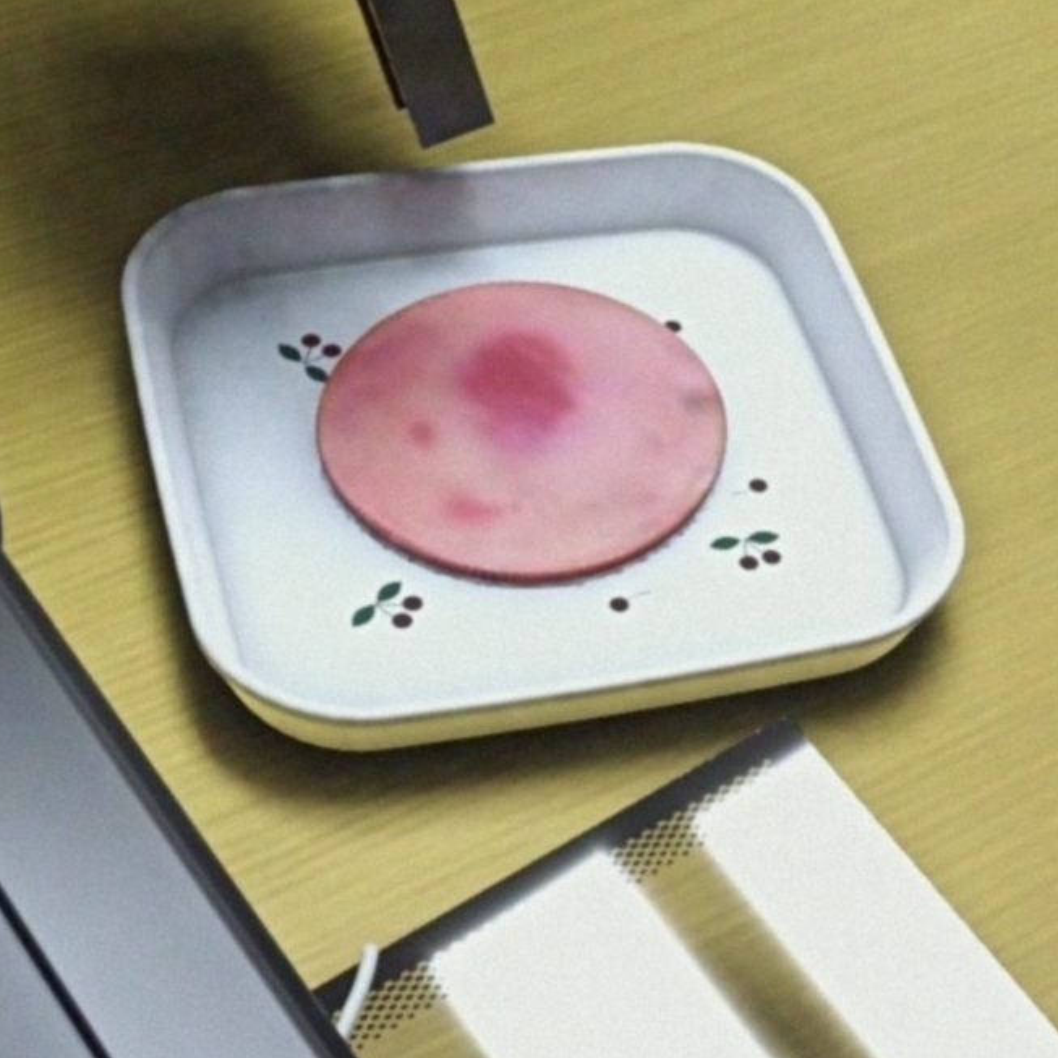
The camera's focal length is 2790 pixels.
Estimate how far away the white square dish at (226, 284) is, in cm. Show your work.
Actual span ≈ 15.1 cm
Edges: (158, 495), (899, 372)
Span in the image = √((899 − 158)² + (495 − 372)²) = 751 px
Depth = focal length × actual span ÷ span in the image = 2790 × 15.1 ÷ 751 = 56.1 cm
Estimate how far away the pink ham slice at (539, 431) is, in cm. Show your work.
Actual span ≈ 8.3 cm
Edges: (316, 431), (727, 431)
Span in the image = 727 − 316 = 411 px
Depth = focal length × actual span ÷ span in the image = 2790 × 8.3 ÷ 411 = 56.3 cm
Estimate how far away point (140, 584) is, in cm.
53.7
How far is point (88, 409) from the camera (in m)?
0.566
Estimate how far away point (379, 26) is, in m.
0.562
